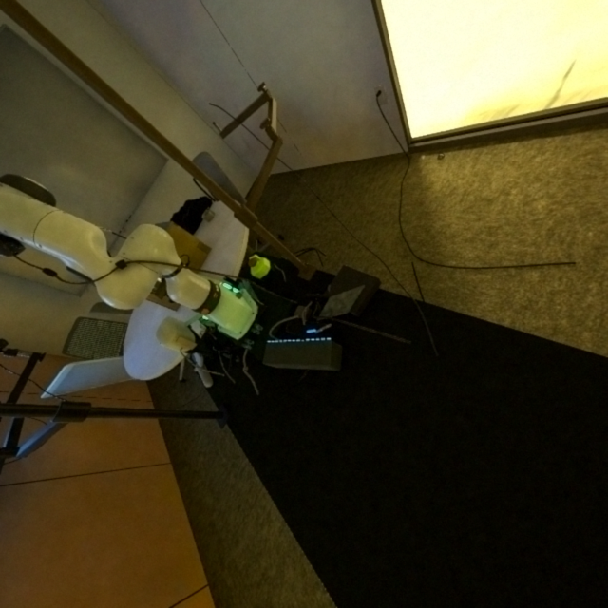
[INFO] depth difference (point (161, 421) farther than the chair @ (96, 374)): 2.2 ft
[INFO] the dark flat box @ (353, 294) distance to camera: 2.0 ft
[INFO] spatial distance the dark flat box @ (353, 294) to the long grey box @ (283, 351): 0.8 ft
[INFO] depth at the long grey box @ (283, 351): 2.1 ft
